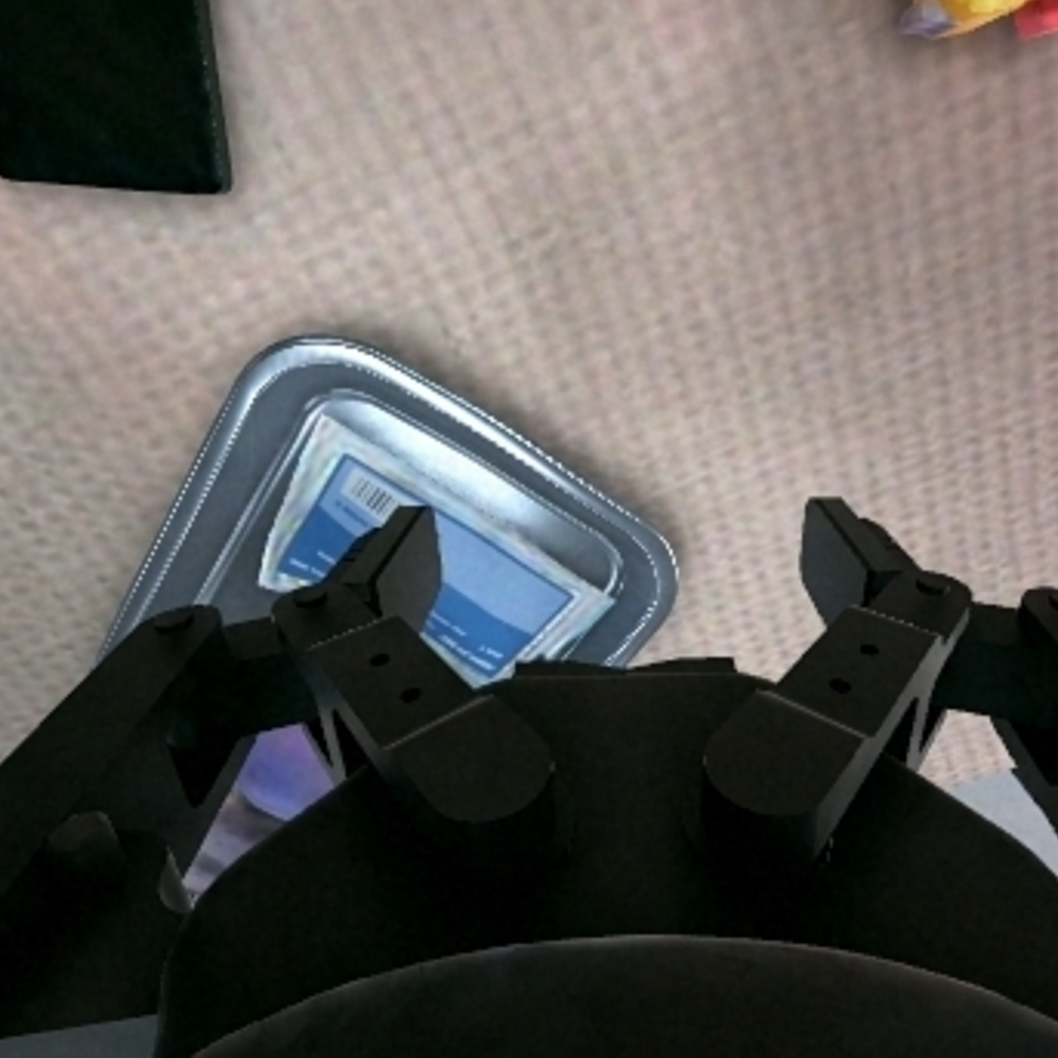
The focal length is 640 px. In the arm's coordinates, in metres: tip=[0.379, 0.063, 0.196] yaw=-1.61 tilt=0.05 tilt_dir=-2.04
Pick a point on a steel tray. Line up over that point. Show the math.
Steel tray: at (445, 442)
Spot straight below the gripper: (604, 404)
Offset right in the picture: about -0.065 m
Offset up in the picture: about -0.014 m
Picture right, in the arm's axes = (cos(yaw), sin(yaw)) = (cos(-1.61), sin(-1.61)) = (-0.039, -0.999)
Picture up, in the arm's axes = (-sin(yaw), cos(yaw)) = (0.999, -0.039)
Move = offset right * picture right + offset up * picture up = -0.065 * (-0.039, -0.999) + (-0.014) * (0.999, -0.039) = (-0.011, 0.065) m
Target = tip + move = (0.379, 0.063) + (-0.011, 0.065) = (0.368, 0.128) m
Distance to move = sqrt((-0.011)^2 + 0.065^2) = 0.066 m
Lined up already (within 0.02 m)? 0.066 >= 0.02, so no
